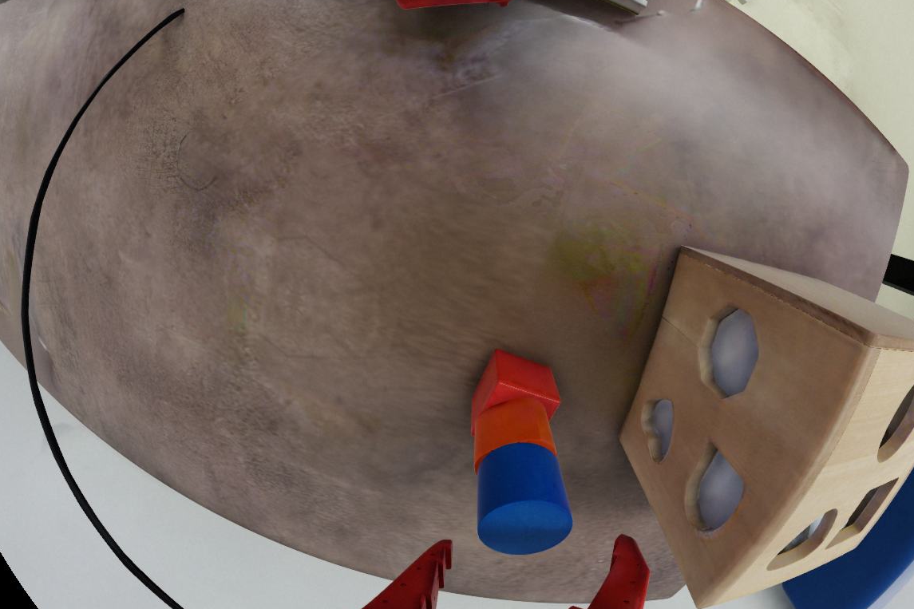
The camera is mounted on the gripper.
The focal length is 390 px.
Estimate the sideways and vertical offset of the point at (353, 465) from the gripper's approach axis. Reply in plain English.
To line the gripper up with the point at (353, 465) in its own frame, it should move 9.9 cm to the left and 3.1 cm down.
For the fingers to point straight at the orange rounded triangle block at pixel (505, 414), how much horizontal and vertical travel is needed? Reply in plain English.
That's 0.5 cm to the right and 3.7 cm up.
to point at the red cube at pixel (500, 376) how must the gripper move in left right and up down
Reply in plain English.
I'd say 0.4 cm to the right and 5.4 cm up.
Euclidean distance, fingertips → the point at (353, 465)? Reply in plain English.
I'd put it at 16.2 cm.
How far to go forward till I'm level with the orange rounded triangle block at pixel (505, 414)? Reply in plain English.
5.0 cm or so.
